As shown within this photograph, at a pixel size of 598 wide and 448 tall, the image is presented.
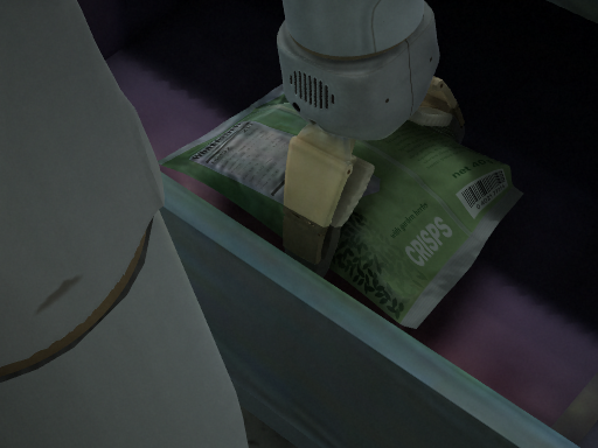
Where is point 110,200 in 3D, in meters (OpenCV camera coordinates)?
(-0.056, -0.007, 0.352)

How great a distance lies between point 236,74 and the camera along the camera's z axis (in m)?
0.953

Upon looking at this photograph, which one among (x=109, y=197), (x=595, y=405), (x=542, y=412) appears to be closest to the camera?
(x=109, y=197)

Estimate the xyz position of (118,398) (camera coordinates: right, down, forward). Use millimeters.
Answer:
(-60, 58, 396)

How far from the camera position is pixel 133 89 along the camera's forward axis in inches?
37.34

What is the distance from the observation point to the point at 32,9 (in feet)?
0.972

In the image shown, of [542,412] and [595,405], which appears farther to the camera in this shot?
[542,412]

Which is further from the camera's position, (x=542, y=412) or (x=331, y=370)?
(x=542, y=412)

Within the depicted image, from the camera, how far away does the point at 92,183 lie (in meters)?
0.341

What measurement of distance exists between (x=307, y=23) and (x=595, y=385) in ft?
0.815

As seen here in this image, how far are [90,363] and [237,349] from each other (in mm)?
390

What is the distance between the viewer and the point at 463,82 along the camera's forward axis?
3.056 feet

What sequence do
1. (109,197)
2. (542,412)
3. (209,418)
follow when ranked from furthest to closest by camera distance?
(542,412) > (209,418) > (109,197)

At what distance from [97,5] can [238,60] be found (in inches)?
4.74

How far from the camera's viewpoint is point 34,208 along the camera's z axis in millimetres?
320

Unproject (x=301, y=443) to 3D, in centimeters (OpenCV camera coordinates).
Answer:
(0.3, 25.1, 135.0)

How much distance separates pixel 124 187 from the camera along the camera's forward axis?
360mm

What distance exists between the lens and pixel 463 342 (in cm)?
77.0

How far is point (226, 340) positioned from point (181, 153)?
138 mm

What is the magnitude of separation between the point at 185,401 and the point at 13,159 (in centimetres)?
15.6

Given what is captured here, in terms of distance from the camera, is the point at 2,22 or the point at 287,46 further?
the point at 287,46

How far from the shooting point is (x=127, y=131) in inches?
14.04

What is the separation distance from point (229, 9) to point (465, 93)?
0.728ft
